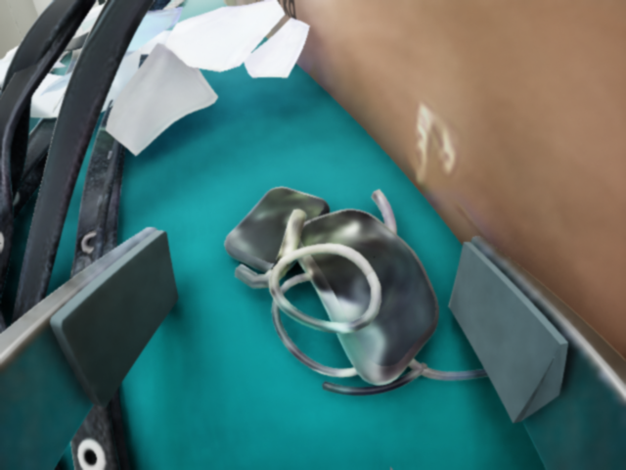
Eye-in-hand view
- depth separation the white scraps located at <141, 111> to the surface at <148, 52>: 5.3cm
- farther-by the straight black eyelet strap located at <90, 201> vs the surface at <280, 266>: 3.0cm
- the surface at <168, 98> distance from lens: 11.4cm
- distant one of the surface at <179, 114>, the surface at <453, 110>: The surface at <179, 114>
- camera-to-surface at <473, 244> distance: 7.2cm
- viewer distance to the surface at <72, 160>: 7.5cm
